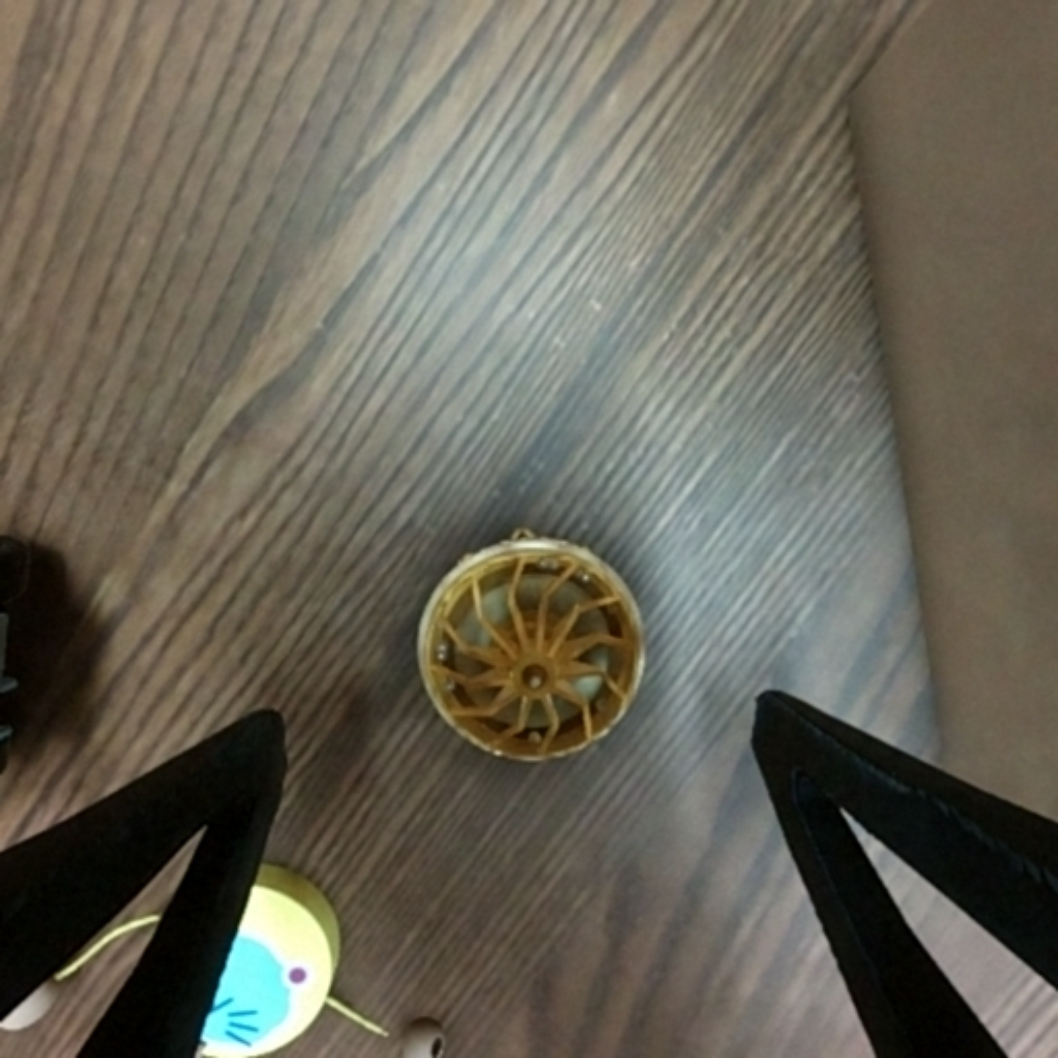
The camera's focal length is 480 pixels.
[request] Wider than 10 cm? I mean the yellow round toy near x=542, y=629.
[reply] No.
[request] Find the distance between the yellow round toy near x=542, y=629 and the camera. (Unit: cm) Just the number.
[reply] 9.9
